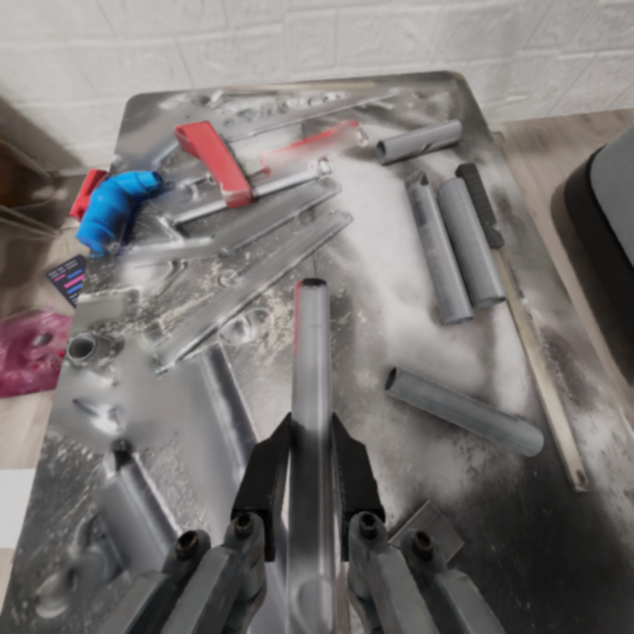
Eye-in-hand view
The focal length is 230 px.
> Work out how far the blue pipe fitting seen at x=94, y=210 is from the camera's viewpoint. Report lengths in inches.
8.2
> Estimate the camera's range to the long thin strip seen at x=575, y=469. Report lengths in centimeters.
16.6
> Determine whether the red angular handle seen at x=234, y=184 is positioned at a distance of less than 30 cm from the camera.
yes
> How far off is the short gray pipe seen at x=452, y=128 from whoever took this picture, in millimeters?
250
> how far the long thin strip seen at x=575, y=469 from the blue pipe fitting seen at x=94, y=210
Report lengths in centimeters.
43.3
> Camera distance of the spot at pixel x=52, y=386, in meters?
0.410
